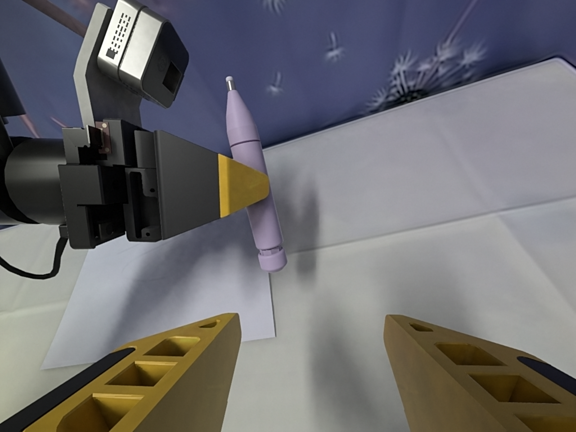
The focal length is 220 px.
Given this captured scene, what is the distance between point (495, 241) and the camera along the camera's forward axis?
199mm

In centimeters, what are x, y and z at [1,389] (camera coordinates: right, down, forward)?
(-34.7, 21.0, 26.7)

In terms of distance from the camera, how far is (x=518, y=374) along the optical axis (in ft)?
0.160

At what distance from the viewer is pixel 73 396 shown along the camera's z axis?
4.5cm

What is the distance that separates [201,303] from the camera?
24.7 cm

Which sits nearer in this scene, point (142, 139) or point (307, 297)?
point (142, 139)

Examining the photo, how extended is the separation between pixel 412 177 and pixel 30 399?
0.501 m

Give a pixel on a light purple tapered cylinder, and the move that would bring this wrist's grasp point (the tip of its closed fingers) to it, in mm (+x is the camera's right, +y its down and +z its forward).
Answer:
(240,122), offset (-40, -105, 58)

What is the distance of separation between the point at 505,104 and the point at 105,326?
1.810ft

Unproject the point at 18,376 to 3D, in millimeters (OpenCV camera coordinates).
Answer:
(-329, 196, 270)

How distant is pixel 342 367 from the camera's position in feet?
0.604

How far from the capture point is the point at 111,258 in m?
0.323

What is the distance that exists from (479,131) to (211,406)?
35.0cm

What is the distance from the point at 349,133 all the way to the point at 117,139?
0.917 ft

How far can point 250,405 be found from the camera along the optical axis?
18.9 centimetres

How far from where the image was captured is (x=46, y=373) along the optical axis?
26.1 cm

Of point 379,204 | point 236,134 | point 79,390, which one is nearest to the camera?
point 79,390

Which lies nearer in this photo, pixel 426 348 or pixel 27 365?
pixel 426 348
